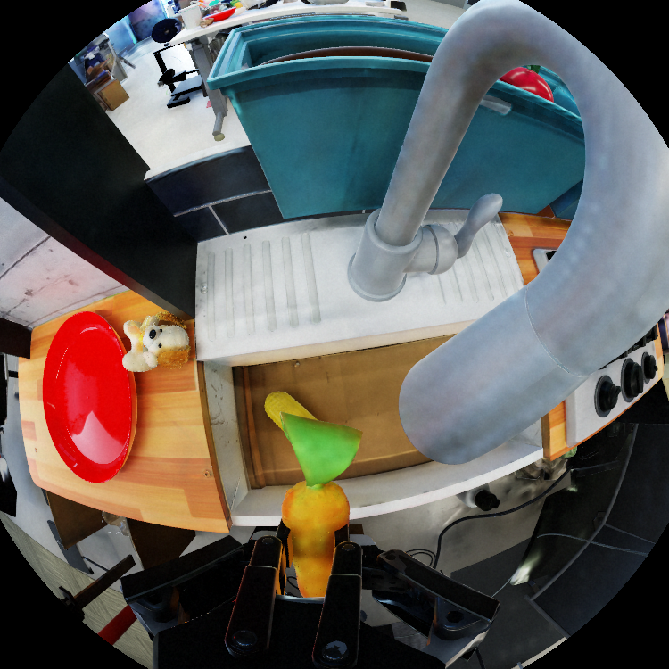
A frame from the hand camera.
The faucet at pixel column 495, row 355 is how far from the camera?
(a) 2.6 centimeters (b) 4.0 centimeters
b
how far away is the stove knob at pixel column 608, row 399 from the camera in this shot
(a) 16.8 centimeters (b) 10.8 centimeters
a
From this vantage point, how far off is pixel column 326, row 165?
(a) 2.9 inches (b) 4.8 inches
b
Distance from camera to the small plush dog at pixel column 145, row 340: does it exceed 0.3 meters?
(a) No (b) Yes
a
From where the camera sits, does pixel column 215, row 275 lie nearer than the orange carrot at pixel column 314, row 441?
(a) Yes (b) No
b
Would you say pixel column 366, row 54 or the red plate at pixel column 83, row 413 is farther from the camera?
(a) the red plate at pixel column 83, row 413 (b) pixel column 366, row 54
a
